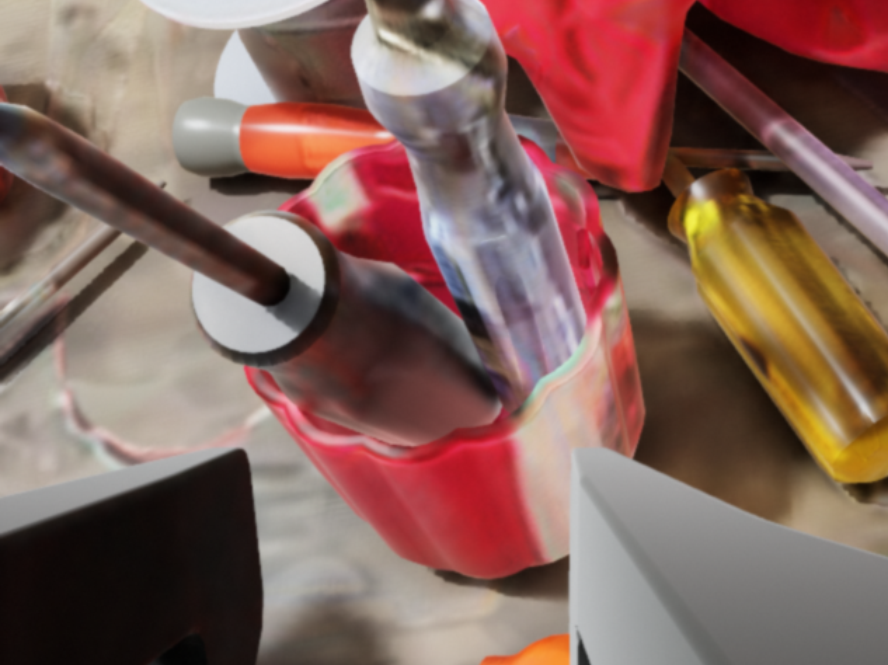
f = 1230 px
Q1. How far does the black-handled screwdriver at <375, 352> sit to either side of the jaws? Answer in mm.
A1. It comes to 9 mm left.

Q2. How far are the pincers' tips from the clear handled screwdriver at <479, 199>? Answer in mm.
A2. 58 mm away.

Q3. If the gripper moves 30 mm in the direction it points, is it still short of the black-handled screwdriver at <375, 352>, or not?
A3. Yes.

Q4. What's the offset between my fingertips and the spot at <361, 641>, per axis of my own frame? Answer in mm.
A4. It needs 18 mm left, 68 mm down and 80 mm forward.

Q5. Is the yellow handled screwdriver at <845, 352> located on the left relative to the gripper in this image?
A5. No.

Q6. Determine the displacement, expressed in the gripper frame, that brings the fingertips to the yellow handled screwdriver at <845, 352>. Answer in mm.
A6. The TCP reaches the yellow handled screwdriver at <845, 352> after a tool-frame translation of 53 mm right, 21 mm down and 84 mm forward.

